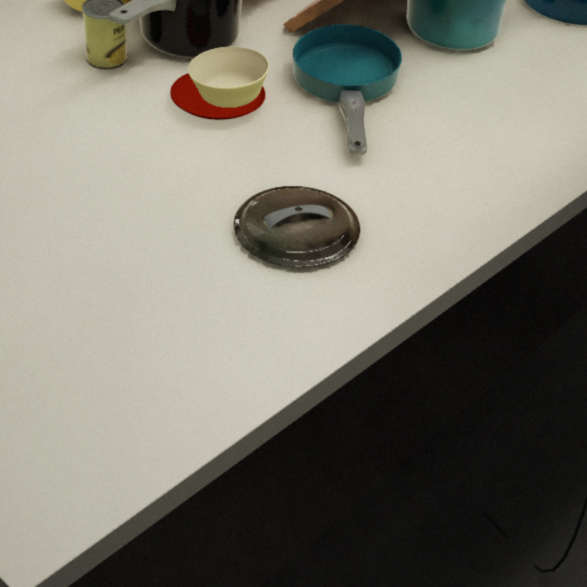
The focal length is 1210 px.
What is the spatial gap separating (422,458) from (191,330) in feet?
3.200

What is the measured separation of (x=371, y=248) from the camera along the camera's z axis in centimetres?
107.7

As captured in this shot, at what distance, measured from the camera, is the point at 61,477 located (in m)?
0.871

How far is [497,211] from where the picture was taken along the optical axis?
112.5cm

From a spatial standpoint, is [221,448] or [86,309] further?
[86,309]

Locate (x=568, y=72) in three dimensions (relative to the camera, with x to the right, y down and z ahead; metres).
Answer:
(0.299, -0.240, 1.311)

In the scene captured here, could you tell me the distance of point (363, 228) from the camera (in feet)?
3.602

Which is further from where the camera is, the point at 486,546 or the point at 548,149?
the point at 486,546

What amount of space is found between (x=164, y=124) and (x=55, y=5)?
267 millimetres

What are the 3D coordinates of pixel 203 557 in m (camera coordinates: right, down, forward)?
(-0.130, 0.381, 1.738)

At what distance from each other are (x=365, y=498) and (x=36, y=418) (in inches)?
39.04

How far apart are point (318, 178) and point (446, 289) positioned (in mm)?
187

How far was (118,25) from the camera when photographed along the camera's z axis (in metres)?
1.247

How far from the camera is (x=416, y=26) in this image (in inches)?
52.50

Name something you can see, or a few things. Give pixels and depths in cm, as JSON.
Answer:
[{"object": "teal frying pan", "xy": [359, 58], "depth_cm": 130.5}, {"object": "teal pot", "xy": [454, 8], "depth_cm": 129.1}, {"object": "dark pot lid", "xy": [286, 211], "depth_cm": 107.4}, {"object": "cream bowl", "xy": [238, 79], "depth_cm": 125.1}]

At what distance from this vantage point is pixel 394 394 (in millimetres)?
1992

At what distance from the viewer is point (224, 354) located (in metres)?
0.971

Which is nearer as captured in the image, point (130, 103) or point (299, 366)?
point (299, 366)
